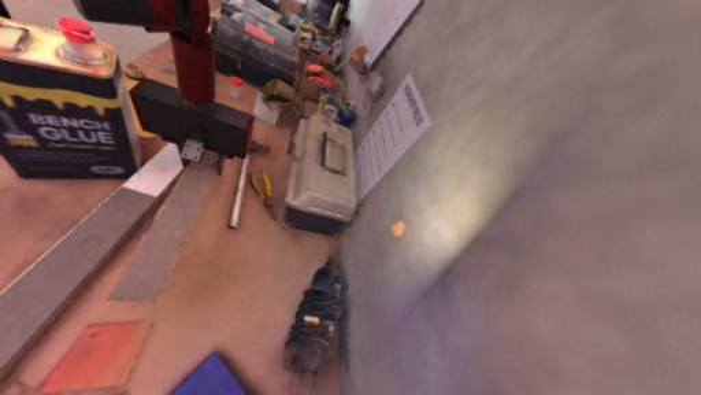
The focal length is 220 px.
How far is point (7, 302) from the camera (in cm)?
30.3
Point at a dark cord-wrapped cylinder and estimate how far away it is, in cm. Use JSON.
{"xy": [300, 360], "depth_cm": 38.2}
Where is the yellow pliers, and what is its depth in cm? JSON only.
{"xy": [266, 202], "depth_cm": 60.5}
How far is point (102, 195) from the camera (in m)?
0.447
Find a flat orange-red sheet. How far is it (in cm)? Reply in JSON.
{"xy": [95, 366], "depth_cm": 31.7}
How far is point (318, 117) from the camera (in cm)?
71.1
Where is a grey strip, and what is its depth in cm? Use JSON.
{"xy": [185, 207], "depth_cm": 40.4}
